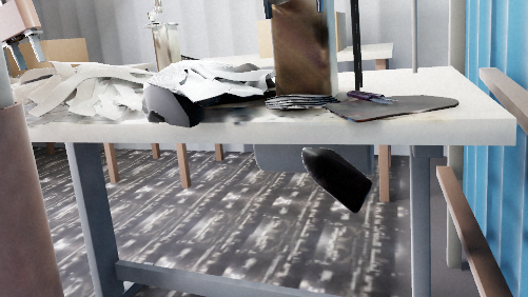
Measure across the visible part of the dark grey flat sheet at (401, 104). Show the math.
Physical size ≈ 19.2 cm
Endpoints: (333, 114), (453, 98)
Size in pixels = √((453 − 333)² + (114 − 98)²) = 121 px
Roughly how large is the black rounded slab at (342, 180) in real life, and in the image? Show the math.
Physical size ≈ 11.7 cm
Endpoints: (303, 148), (365, 199)
Size in pixels = √((365 − 303)² + (199 − 148)²) = 80 px
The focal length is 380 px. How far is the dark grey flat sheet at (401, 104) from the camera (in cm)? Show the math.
Distance from the camera = focal length × physical size ÷ size in pixels = 380 × 19.2 ÷ 121 = 60.3 cm
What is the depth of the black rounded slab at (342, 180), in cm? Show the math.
Distance from the camera = focal length × physical size ÷ size in pixels = 380 × 11.7 ÷ 80 = 55.6 cm
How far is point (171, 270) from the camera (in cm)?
122.2
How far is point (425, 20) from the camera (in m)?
2.277
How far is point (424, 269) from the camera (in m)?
0.825
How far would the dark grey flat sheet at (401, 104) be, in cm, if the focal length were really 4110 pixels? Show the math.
Distance from the camera = focal length × physical size ÷ size in pixels = 4110 × 19.2 ÷ 121 = 652.2 cm
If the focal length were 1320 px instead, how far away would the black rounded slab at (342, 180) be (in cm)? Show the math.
Distance from the camera = focal length × physical size ÷ size in pixels = 1320 × 11.7 ÷ 80 = 193.0 cm
